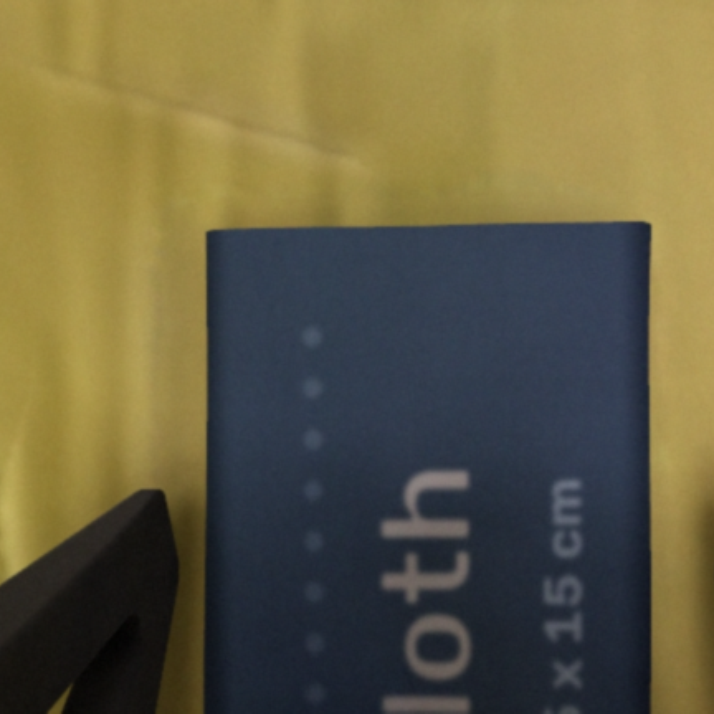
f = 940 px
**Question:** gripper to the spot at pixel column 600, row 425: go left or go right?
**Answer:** right

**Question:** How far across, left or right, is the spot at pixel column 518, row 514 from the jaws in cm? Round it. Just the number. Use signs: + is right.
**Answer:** 1

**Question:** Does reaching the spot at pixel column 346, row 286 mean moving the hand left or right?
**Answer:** left

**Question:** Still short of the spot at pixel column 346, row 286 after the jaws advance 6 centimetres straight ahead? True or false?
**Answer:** false

